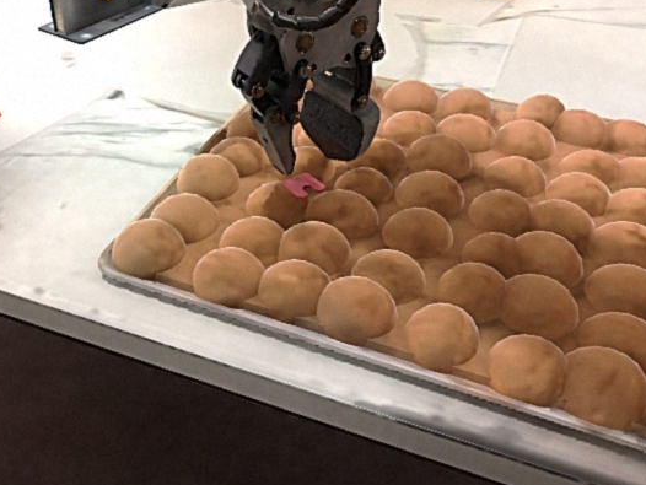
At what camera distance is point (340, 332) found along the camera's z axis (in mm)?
412

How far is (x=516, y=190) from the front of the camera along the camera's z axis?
0.530 metres

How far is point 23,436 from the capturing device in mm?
1168

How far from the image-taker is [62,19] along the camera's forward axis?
73.0 cm

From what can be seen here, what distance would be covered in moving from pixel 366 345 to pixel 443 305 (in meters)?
0.048

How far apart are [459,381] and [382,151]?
0.203m

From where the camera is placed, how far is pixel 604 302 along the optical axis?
442mm

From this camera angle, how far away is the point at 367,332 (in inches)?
16.16

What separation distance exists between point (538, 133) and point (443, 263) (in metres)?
0.165

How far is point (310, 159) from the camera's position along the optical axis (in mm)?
531

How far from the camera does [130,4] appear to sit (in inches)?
31.35

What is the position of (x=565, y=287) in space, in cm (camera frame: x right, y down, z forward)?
(13.8, 2.6, 44.5)

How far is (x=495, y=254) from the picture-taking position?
0.460m

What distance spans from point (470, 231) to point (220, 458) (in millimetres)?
800

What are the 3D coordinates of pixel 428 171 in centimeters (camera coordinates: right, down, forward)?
(7.2, -4.9, 52.6)

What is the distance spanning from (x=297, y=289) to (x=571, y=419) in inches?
6.08

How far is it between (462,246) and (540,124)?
0.511 feet

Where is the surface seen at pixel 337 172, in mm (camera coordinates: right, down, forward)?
(9, -51, 544)
